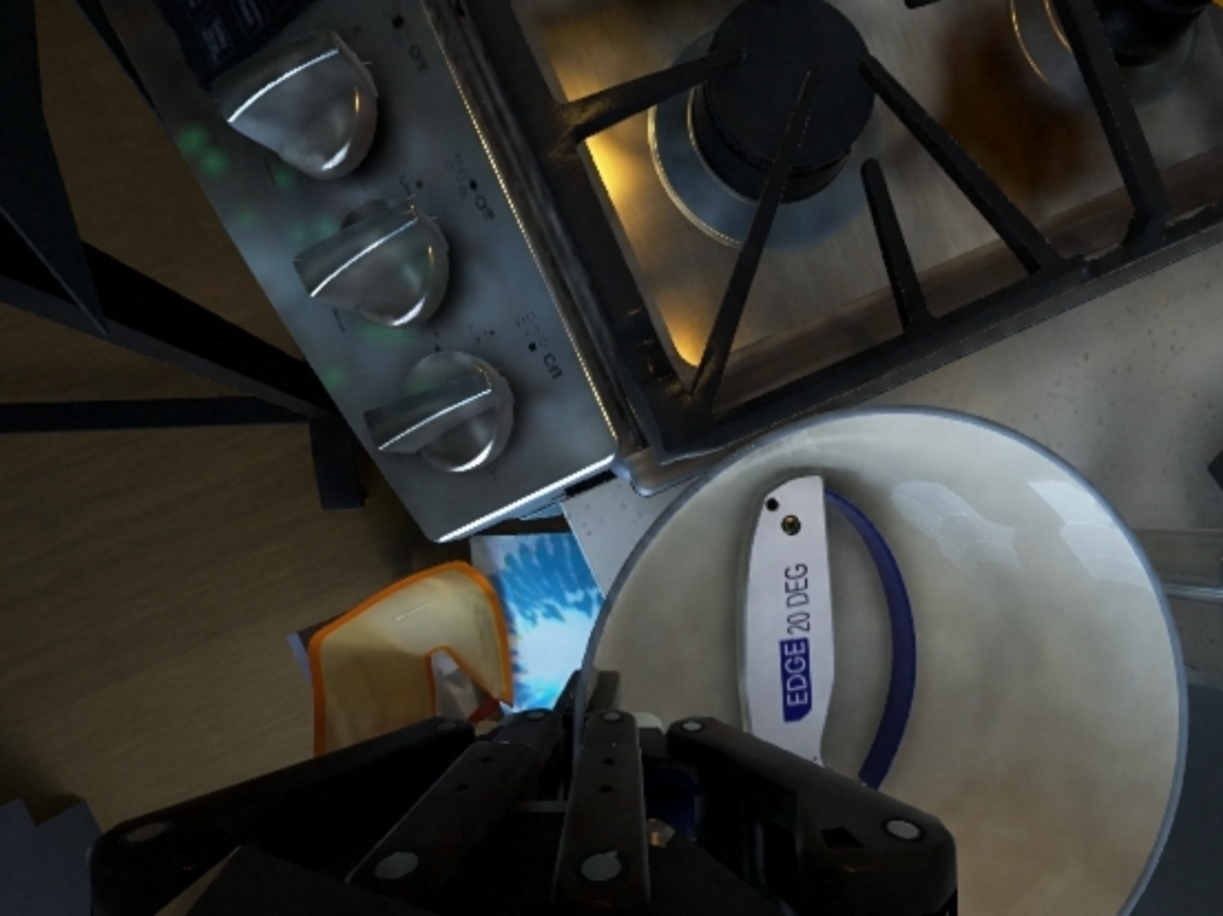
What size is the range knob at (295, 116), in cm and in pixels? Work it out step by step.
Actual size ≈ 5.3 cm
Endpoints: (256, 143), (365, 68)
Size in the image = √((365 − 256)² + (143 − 68)²) = 132 px
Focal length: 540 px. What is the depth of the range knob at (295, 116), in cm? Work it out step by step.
Distance from the camera = focal length × actual size ÷ size in the image = 540 × 5.3 ÷ 132 = 21.7 cm
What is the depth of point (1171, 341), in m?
0.300
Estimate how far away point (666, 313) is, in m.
0.299
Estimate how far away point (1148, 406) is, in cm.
29.9
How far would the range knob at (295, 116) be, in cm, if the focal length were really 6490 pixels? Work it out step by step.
Distance from the camera = focal length × actual size ÷ size in the image = 6490 × 5.3 ÷ 132 = 260.6 cm
